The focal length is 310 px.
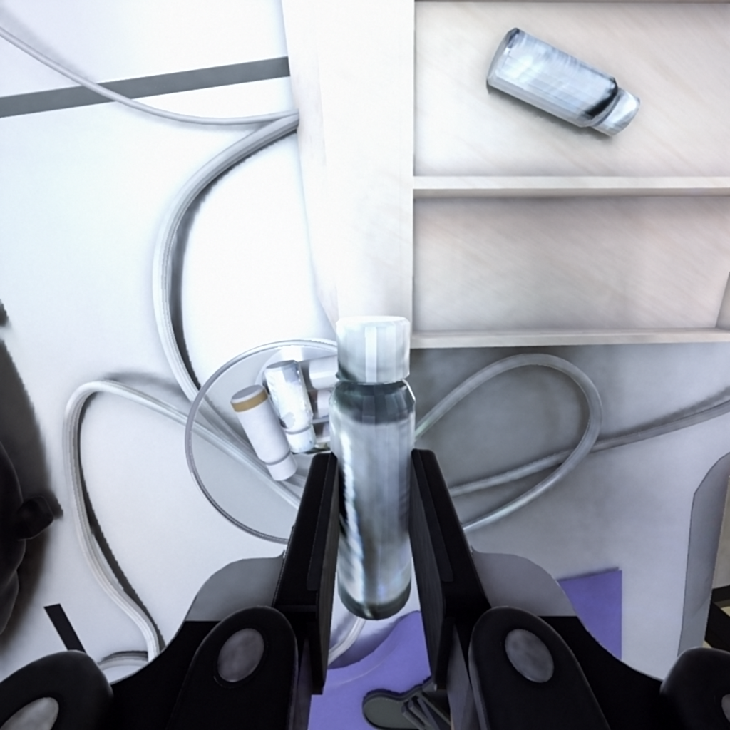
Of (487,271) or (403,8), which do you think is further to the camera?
(487,271)

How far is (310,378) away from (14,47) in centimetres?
24.5

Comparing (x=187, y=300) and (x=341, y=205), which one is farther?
(x=187, y=300)

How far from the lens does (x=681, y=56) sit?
6.91 inches

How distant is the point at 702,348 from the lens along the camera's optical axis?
24.1 cm

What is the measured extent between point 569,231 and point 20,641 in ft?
1.773

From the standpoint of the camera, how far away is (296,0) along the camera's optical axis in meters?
0.154

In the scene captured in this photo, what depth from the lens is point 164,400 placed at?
0.222 metres

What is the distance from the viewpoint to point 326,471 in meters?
0.068

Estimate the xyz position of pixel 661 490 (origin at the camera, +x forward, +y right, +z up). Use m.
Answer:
(0.272, 0.264, -0.111)

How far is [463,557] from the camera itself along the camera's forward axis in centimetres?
4.8

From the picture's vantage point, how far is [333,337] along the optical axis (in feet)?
0.719

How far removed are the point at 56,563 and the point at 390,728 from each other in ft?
1.151

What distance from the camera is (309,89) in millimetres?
160

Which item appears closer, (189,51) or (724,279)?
(189,51)

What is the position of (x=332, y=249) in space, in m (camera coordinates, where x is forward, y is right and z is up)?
(0.173, -0.018, 0.066)

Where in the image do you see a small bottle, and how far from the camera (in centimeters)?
(302, 439), 19.0 centimeters

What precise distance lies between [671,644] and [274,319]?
51.6 centimetres
